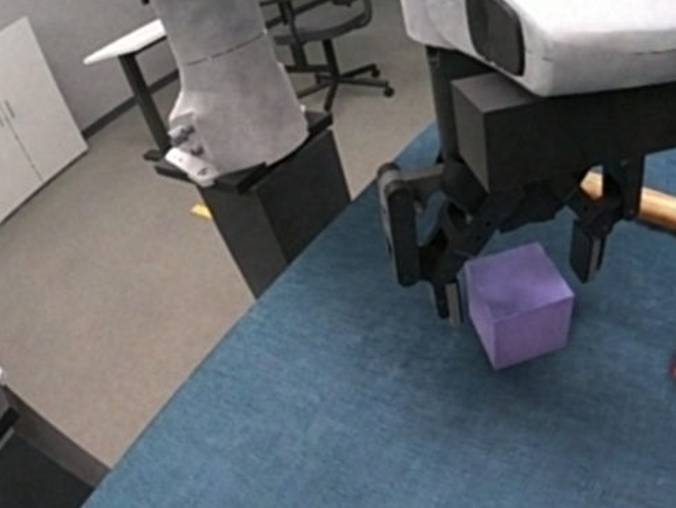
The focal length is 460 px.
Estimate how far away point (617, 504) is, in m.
0.210
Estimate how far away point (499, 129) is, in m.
0.112
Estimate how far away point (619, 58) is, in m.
0.094
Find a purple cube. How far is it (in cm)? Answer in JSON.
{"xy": [513, 328], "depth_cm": 25.8}
